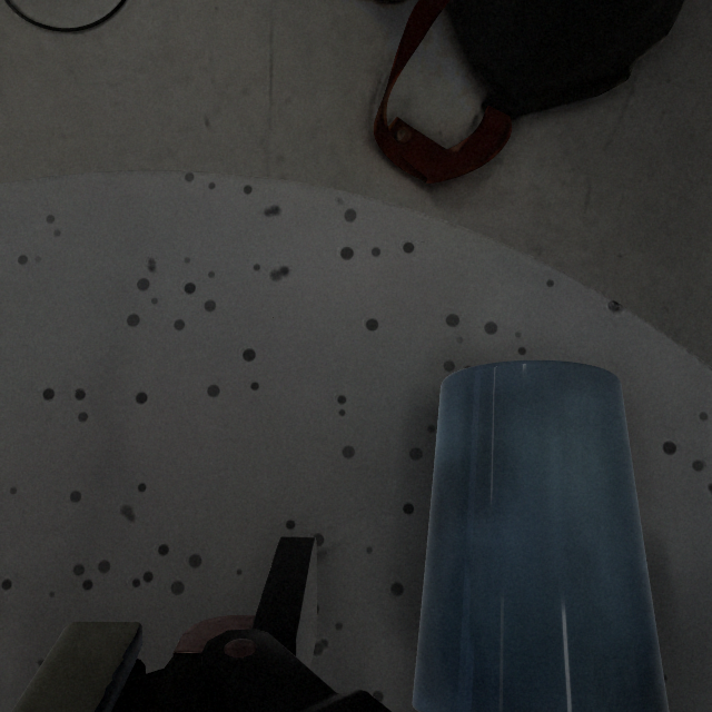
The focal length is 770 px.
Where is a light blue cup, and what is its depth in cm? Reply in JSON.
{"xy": [521, 433], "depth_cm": 14.6}
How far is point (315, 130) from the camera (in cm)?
82.1
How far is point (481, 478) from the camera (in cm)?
14.6
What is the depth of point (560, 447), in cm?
14.4
